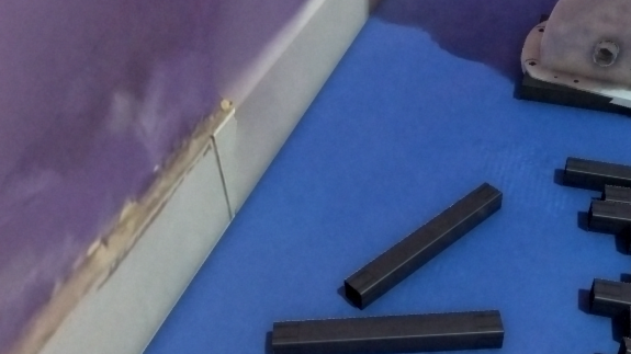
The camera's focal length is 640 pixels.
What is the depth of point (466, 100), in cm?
72.4
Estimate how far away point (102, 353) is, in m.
0.446
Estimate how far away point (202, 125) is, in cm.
53.3
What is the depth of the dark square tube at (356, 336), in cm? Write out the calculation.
True size ≈ 16.8 cm
Edge pixels: (272, 341), (503, 328)
Size in the image = √((503 − 272)² + (341 − 328)²) = 231 px
Depth = focal length × true size / size in the image = 640 × 16.8 / 231 = 46.5 cm
